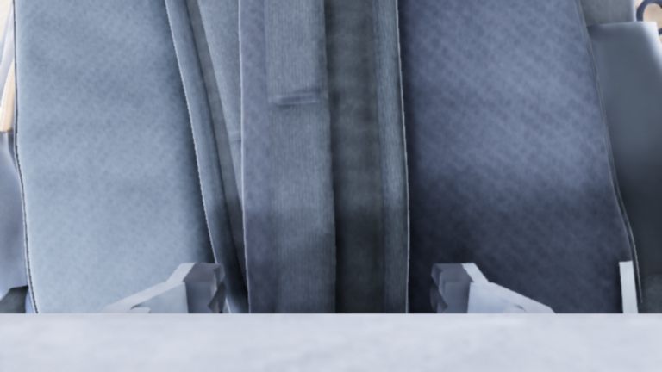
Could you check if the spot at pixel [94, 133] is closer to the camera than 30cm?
Yes

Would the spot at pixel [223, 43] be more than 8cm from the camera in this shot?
Yes

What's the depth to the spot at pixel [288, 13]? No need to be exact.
~15cm

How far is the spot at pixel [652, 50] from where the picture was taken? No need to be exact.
~16cm

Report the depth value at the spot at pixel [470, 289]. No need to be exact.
~14cm

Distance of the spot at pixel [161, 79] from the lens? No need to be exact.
~19cm

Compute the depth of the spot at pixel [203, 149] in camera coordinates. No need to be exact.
~18cm

